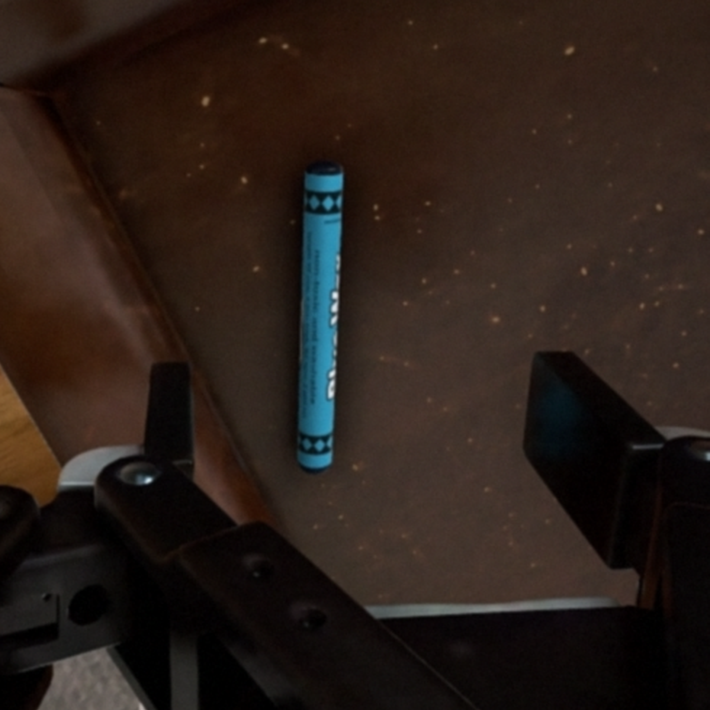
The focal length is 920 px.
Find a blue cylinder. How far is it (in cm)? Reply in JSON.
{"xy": [311, 445], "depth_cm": 22.1}
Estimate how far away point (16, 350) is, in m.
0.187
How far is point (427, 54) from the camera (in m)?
0.202
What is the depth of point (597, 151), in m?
0.211
